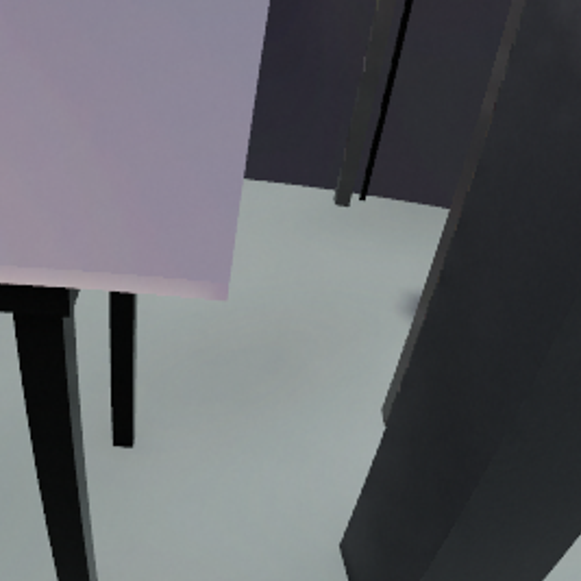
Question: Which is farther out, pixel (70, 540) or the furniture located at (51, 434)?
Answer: Pixel (70, 540).

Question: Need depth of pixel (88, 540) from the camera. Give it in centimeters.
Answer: Approximately 41.7 centimeters.

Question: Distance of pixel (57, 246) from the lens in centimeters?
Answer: Approximately 25.7 centimeters.

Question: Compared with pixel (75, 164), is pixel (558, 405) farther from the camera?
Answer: Yes.

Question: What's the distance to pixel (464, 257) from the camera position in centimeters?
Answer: Approximately 45.3 centimeters.

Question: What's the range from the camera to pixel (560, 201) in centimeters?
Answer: Approximately 34.7 centimeters.

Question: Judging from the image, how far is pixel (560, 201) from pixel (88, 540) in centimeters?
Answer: Approximately 37.2 centimeters.

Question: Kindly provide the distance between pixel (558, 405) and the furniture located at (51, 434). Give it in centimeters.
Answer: Approximately 30.2 centimeters.

